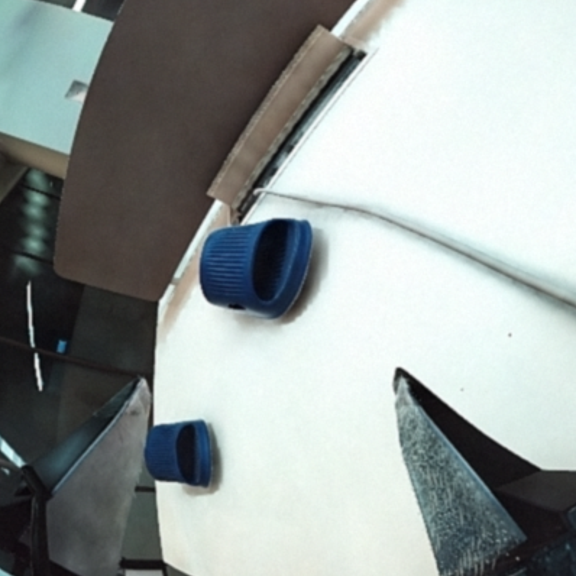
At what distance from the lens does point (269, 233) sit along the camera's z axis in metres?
0.382

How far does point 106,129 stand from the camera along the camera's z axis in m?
0.454

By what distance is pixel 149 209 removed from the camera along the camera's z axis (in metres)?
0.613

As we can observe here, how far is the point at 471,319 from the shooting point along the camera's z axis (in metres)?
0.174

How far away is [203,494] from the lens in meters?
0.416

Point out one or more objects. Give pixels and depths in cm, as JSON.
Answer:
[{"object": "blue slipper", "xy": [256, 262], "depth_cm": 40.3}, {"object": "beige cable box lid", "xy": [245, 159], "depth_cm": 53.4}]

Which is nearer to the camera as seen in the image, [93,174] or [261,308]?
[261,308]

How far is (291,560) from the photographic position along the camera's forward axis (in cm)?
23.3

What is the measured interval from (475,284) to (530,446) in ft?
0.345

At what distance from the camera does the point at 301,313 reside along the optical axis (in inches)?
12.81

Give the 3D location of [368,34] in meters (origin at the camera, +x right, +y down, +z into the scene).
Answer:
(0.116, -0.364, 0.343)

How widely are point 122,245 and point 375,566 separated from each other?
743mm

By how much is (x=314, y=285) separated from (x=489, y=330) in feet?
0.605

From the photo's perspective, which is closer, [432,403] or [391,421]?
[432,403]

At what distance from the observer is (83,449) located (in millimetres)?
65

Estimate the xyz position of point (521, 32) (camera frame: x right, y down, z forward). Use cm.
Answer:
(19.7, -20.8, 14.9)

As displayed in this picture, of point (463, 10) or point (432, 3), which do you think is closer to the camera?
point (463, 10)

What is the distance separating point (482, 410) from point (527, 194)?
13.4 centimetres
